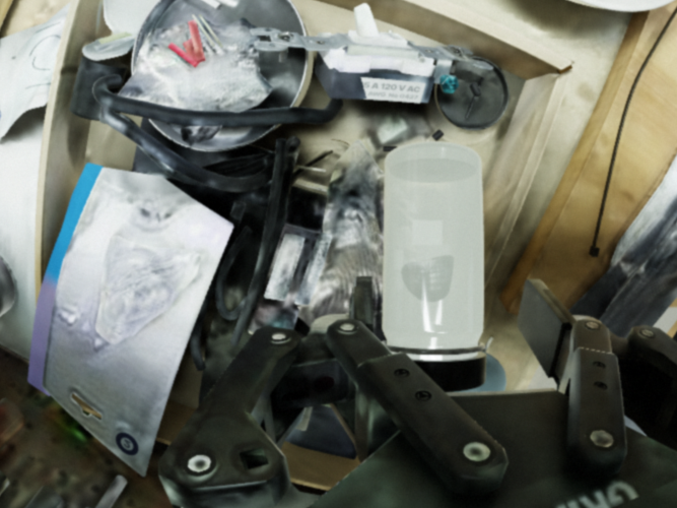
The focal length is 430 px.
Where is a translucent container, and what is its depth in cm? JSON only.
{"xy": [422, 298], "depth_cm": 17.2}
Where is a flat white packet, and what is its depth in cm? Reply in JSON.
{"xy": [105, 345], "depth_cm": 19.7}
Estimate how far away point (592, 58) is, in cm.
20.4
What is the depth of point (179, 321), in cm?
19.4
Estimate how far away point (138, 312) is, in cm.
18.3
